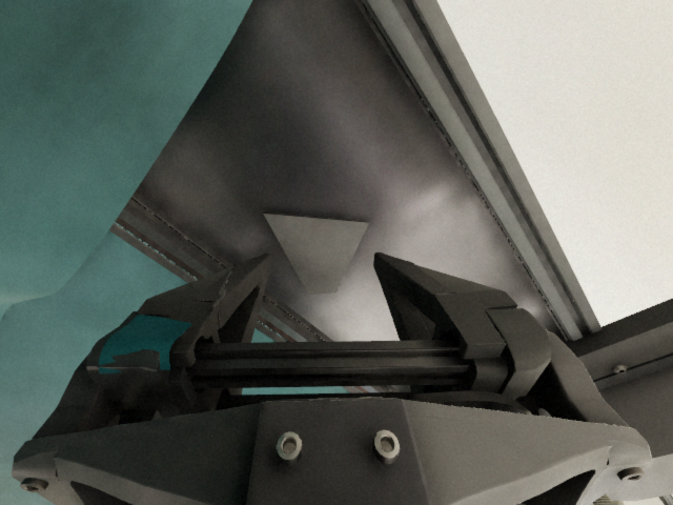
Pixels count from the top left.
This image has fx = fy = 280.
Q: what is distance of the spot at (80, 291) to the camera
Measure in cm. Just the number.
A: 19.8
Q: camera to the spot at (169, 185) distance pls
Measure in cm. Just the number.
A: 15.9
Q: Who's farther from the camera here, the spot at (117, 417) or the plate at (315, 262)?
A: plate at (315, 262)
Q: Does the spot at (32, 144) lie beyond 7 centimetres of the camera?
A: yep
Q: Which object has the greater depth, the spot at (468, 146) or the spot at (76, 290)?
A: spot at (76, 290)
